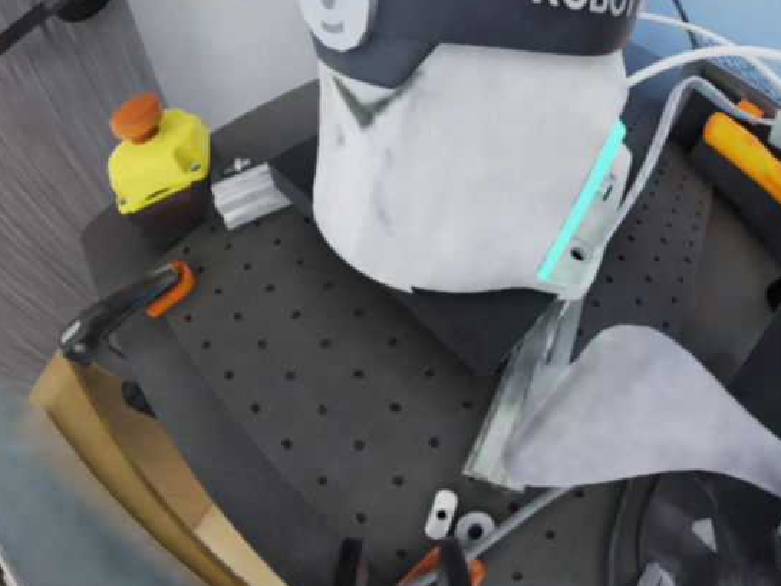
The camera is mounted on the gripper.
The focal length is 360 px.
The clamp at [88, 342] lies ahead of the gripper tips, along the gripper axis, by 0.065 metres.
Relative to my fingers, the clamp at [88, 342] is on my left.
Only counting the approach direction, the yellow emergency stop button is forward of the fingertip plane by 0.097 metres.
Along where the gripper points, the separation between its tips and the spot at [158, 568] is 0.053 metres.
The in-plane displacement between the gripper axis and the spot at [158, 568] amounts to 0.159 metres to the left and 0.092 metres down.
